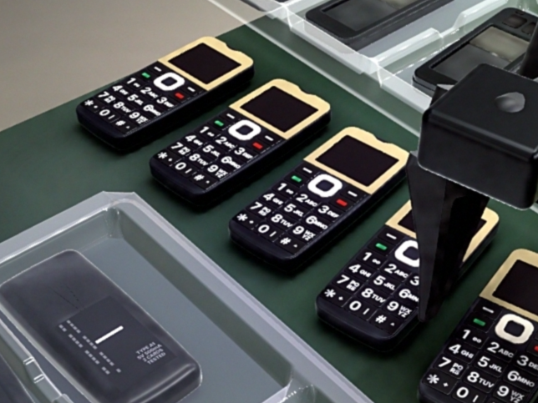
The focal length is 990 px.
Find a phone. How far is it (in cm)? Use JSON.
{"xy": [154, 367], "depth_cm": 43.6}
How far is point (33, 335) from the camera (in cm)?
45.4
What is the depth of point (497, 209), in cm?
53.8
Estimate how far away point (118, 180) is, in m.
0.55
